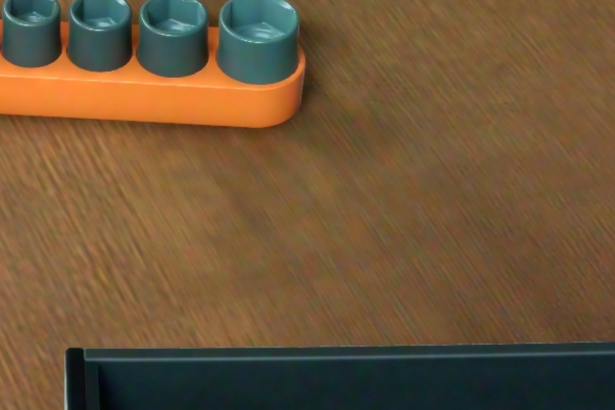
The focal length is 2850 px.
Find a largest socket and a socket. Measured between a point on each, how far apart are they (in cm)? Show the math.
Largest socket: at (255, 48), depth ≈ 54.3 cm
Socket: at (162, 42), depth ≈ 54.4 cm
Gap in the image plane ≈ 1.8 cm
Depth gap = 54.4 - 54.3 = 0.1 cm
Distance = √(gap in the image plane² + depth gap²) = √(1.8² + 0.1²) = 1.8 cm
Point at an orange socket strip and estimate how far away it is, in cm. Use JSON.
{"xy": [74, 91], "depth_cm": 55.0}
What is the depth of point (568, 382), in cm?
40.1
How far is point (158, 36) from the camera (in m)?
0.544
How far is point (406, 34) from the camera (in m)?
0.579
